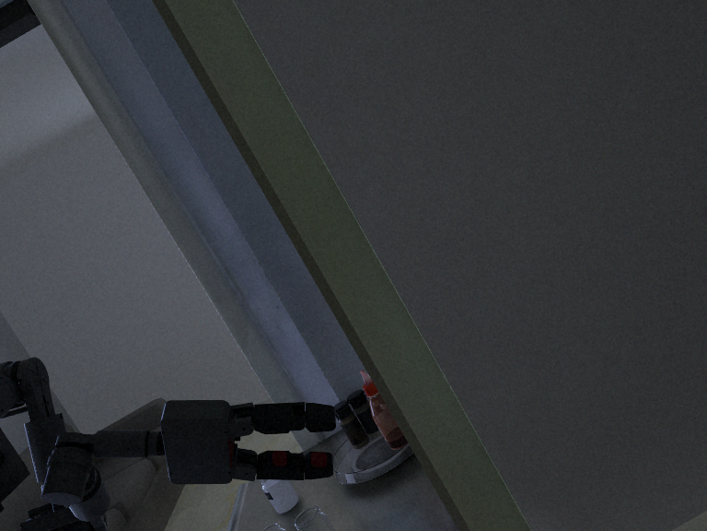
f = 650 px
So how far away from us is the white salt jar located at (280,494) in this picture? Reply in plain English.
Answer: Around 1.33 m.
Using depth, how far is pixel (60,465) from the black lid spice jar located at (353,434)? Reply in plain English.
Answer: About 0.57 m.
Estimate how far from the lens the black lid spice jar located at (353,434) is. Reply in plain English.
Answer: It's about 1.37 m away.
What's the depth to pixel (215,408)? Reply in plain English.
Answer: Depth: 1.12 m.
